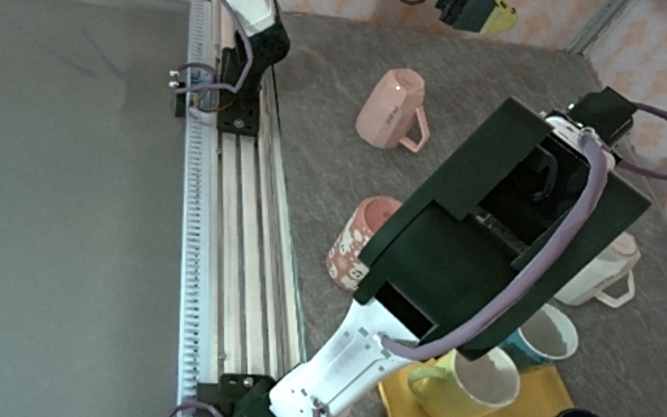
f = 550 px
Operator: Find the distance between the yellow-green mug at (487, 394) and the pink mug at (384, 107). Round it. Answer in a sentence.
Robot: Measured point to point, the yellow-green mug at (487, 394) and the pink mug at (384, 107) are 47cm apart.
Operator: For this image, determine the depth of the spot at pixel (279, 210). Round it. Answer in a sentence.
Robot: The scene depth at the spot at pixel (279, 210) is 85cm.
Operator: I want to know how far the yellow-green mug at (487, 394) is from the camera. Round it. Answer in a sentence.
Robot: The image puts the yellow-green mug at (487, 394) at a depth of 70cm.
